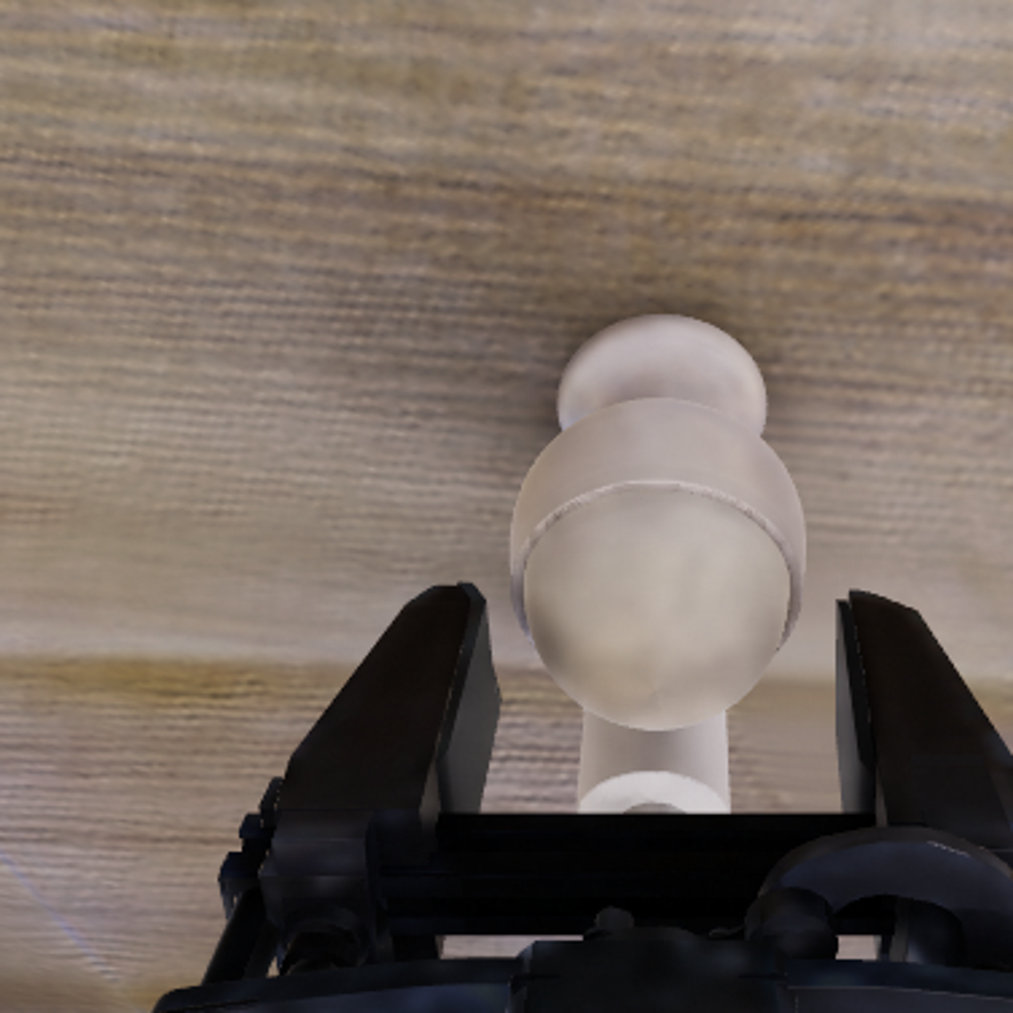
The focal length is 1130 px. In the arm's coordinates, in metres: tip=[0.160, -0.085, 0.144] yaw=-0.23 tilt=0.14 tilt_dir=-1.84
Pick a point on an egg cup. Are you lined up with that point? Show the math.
Egg cup: at (699, 399)
Spot straight below the gripper: (667, 472)
Offset right in the image ≈ 0.006 m
Offset up in the image ≈ 0.010 m
Image right, in the arm's axes = (cos(yaw), sin(yaw)) = (cos(-0.23), sin(-0.23)) = (0.974, -0.228)
Image up, in the arm's axes = (-sin(yaw), cos(yaw)) = (0.228, 0.974)
Move = offset right * image right + offset up * image up = 0.006 * (0.974, -0.228) + 0.010 * (0.228, 0.974) = (0.008, 0.008) m
Target = tip + move = (0.160, -0.085) + (0.008, 0.008) = (0.168, -0.077) m
Length of the move = sqrt(0.008^2 + 0.008^2) = 0.011 m
Lined up (within 0.02 m)? 0.011 < 0.02, so yes
